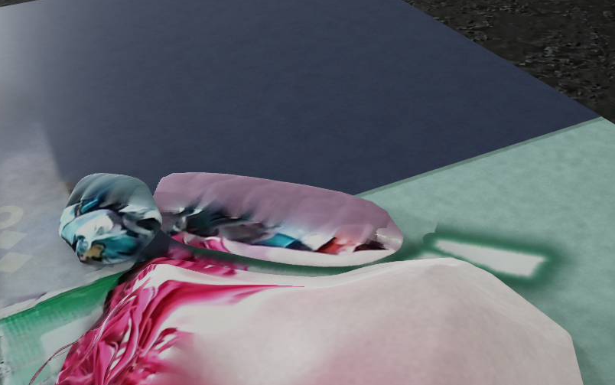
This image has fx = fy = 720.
What's the depth of the teal rag at (127, 223) in this frame?
(A) 24.3 cm
(B) 50.8 cm
B
Depth estimate for point (281, 224), please.
(A) 51.0 cm
(B) 23.8 cm
A
Report the depth value at point (218, 319).
(A) 73.9 cm
(B) 144.8 cm
(C) 37.7 cm
C
Which of these two is further from the camera: point (116, 342), point (273, 181)?
(A) point (116, 342)
(B) point (273, 181)
B
